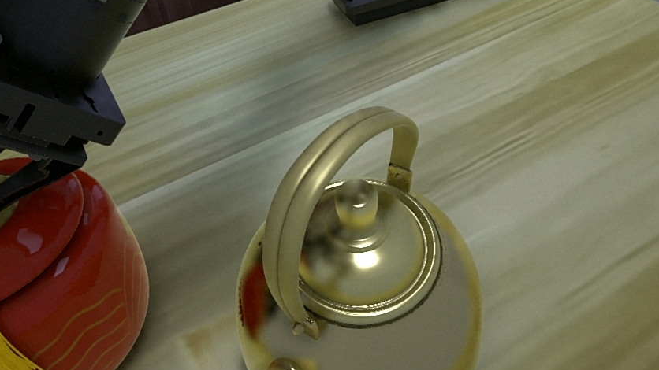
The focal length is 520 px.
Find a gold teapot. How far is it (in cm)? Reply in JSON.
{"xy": [366, 360], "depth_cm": 21.0}
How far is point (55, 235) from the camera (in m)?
0.258
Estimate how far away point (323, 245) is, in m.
0.229
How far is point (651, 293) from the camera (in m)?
0.314
